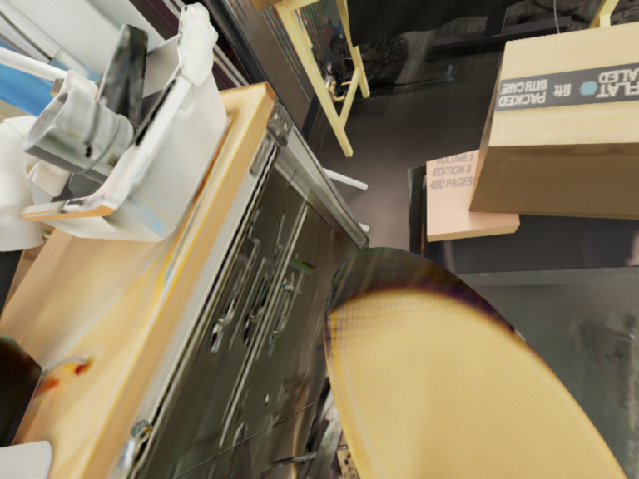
1. Compute the depth of the peach book at (448,205) in camera coordinates. Tell me briefly.
Estimated at 0.622 meters.
2. What is the distance between the camera and the spot at pixel (562,432)? Tell me briefly.
0.268 meters from the camera.
3. How far from the camera would you say the spot at pixel (544,112) is? Tell me briefly.
About 0.359 meters from the camera.
4. What's the spatial distance between the spot at pixel (135,155) and the tub at (126,126)? Tell me briefly.
Roughly 0.068 meters.
5. what's the real distance the spot at pixel (562,432) to the peach book at (448,205)
Tell me briefly.
Approximately 0.473 meters.
6. Figure out whether the spot at pixel (6,338) or the spot at pixel (553,420) is nearer the camera. Answer in a sentence.
The spot at pixel (553,420) is in front.
7. i need the depth for the spot at pixel (458,42)
Tell me briefly.
Roughly 1.444 meters from the viewpoint.
8. which one closer to camera, the spot at pixel (82,229) or the tub at (126,126)? Tell me briefly.
The tub at (126,126), I think.
